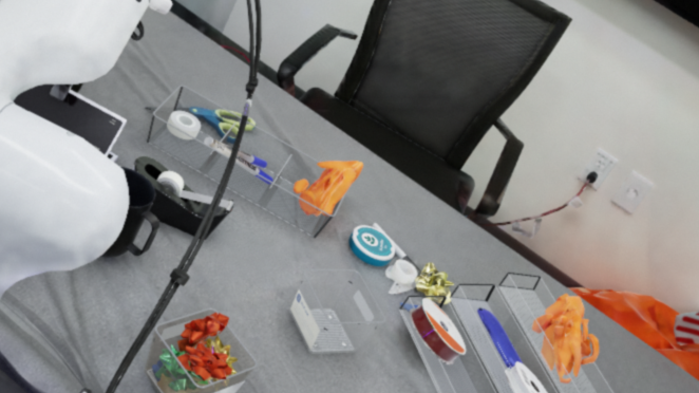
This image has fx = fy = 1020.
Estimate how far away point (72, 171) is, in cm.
81.3
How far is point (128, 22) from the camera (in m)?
0.890
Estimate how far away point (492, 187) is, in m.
2.315
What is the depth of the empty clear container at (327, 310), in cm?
144.1
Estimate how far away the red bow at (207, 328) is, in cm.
127.5
